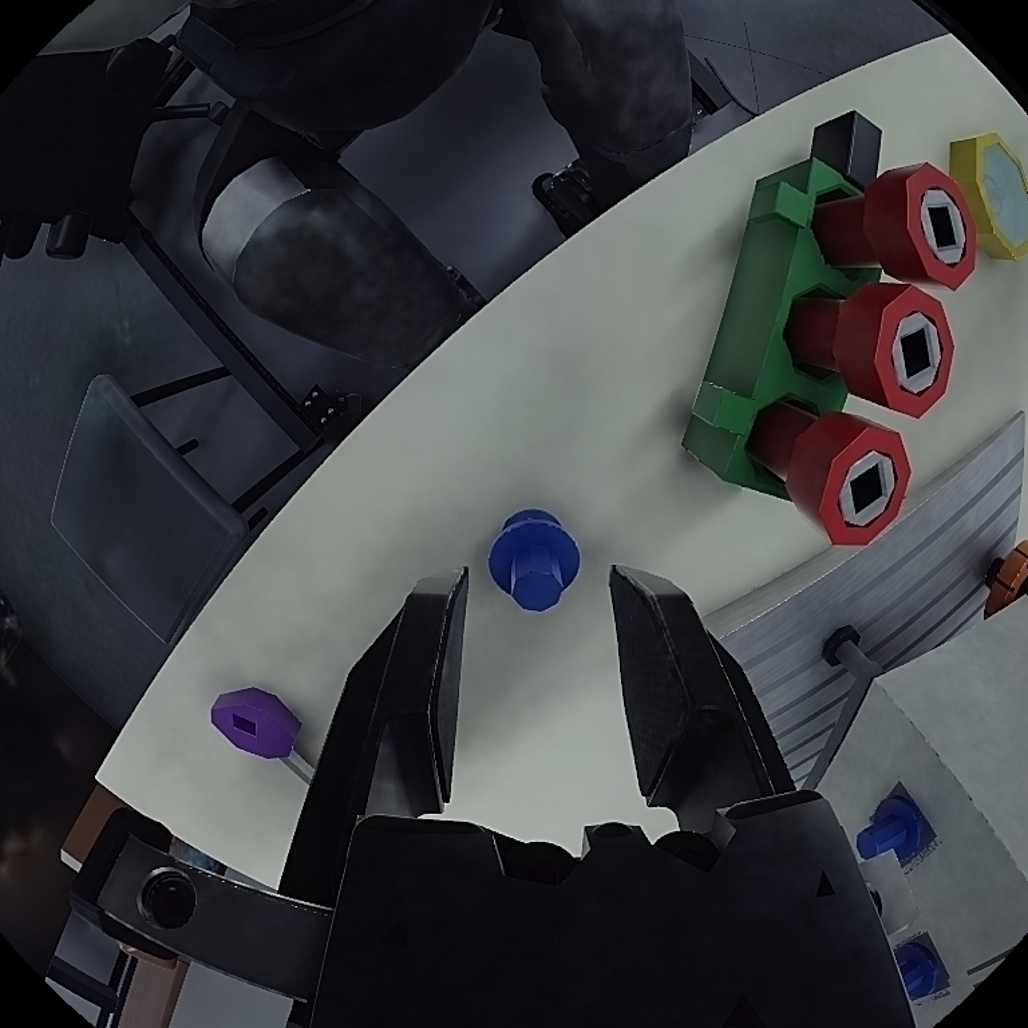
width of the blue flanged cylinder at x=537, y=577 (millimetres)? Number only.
23

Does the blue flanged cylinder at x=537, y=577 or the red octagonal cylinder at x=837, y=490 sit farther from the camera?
blue flanged cylinder

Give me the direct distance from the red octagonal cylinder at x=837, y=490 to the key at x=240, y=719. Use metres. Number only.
0.220

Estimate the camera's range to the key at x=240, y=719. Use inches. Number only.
6.3

